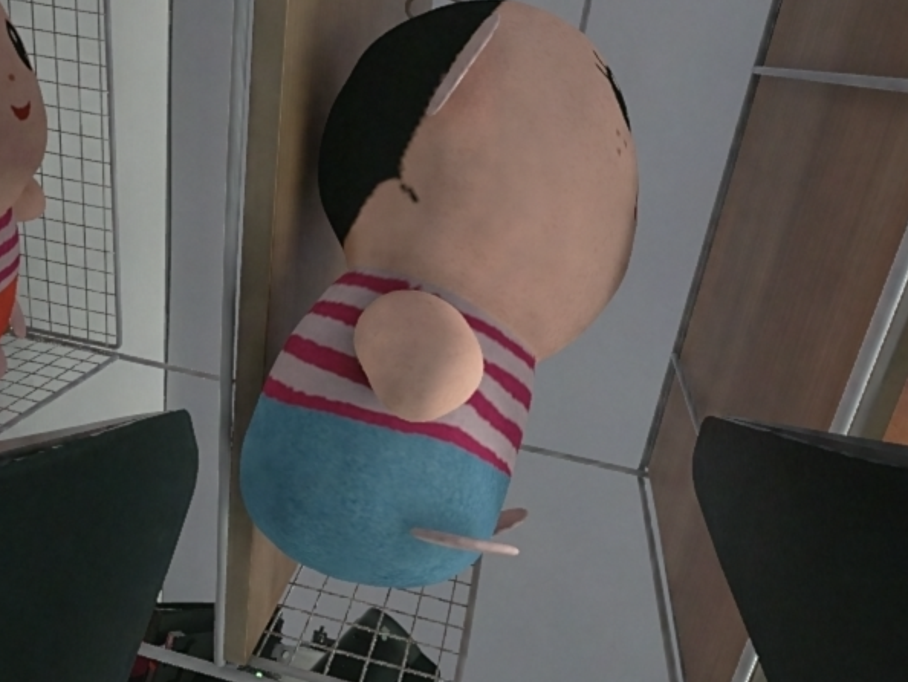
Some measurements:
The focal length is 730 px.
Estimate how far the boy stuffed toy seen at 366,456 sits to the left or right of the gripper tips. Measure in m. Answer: 0.019 metres left.
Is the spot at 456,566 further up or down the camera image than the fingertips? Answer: Down.
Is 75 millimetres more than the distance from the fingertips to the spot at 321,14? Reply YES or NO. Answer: NO.
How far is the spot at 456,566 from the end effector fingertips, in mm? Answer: Roughly 103 millimetres.
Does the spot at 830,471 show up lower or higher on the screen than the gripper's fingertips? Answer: Lower.
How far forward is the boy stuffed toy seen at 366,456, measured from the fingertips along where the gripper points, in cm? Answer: Roughly 3.7 centimetres.
